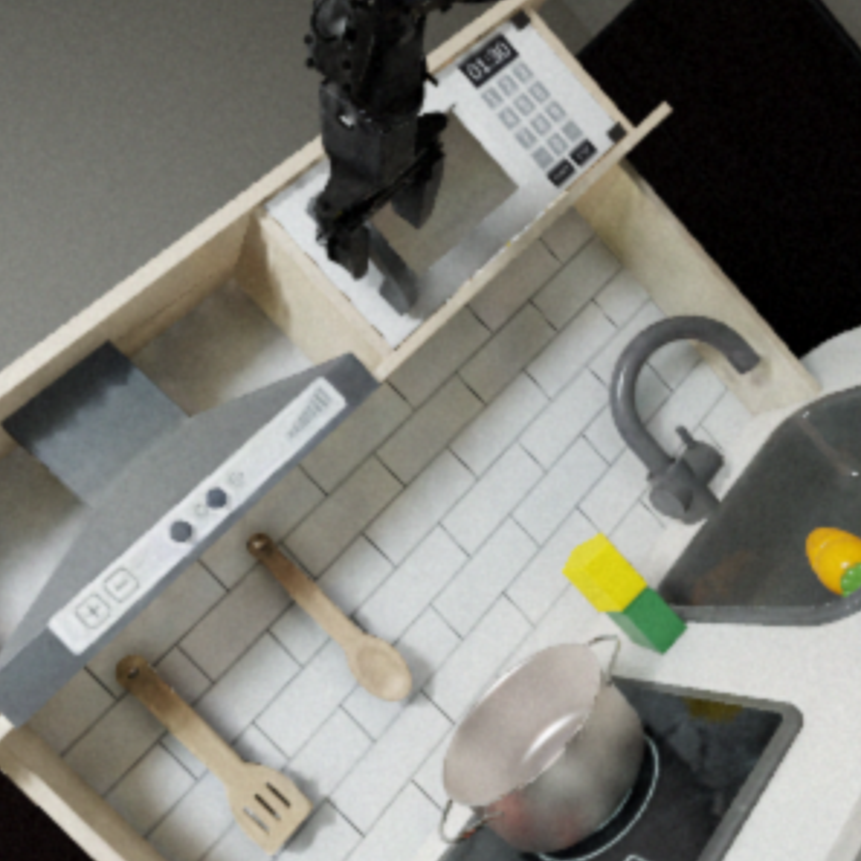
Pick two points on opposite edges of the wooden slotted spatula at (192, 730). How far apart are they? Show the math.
Actual size ≈ 15.7 cm
Opposite edges: (121, 659), (292, 830)
Apparent size = √((292 − 121)² + (830 − 659)²) = 242 px
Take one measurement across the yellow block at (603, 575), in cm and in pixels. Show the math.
Actual size ≈ 5.0 cm
Opposite edges: (577, 546), (628, 603)
Apparent size = √((628 − 577)² + (603 − 546)²) = 76 px
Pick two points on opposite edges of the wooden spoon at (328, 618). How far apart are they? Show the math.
Actual size ≈ 15.4 cm
Opposite edges: (249, 539), (405, 695)
Apparent size = √((405 − 249)² + (695 − 539)²) = 221 px
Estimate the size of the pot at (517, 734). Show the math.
Actual size ≈ 12.4 cm
Opposite edges: (540, 649), (540, 851)
Apparent size = 851 − 649 = 202 px
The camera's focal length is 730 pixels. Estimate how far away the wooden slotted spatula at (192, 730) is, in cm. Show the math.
Depth = focal length × actual size ÷ apparent size = 730 × 15.7 ÷ 242 = 47.4 cm
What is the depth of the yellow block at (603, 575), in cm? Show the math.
Depth = focal length × actual size ÷ apparent size = 730 × 5.0 ÷ 76 = 48.0 cm
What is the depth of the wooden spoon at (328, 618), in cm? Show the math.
Depth = focal length × actual size ÷ apparent size = 730 × 15.4 ÷ 221 = 50.9 cm
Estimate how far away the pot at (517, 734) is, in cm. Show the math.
Depth = focal length × actual size ÷ apparent size = 730 × 12.4 ÷ 202 = 44.8 cm
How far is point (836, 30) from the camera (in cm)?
151.9
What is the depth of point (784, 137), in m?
1.62
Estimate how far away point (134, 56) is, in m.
1.95
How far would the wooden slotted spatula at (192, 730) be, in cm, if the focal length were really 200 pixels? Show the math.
Depth = focal length × actual size ÷ apparent size = 200 × 15.7 ÷ 242 = 13.0 cm
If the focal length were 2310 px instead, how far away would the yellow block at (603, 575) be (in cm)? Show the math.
Depth = focal length × actual size ÷ apparent size = 2310 × 5.0 ÷ 76 = 152.0 cm
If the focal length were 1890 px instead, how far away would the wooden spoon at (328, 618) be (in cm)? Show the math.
Depth = focal length × actual size ÷ apparent size = 1890 × 15.4 ÷ 221 = 131.7 cm
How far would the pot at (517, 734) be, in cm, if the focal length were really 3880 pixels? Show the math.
Depth = focal length × actual size ÷ apparent size = 3880 × 12.4 ÷ 202 = 238.2 cm
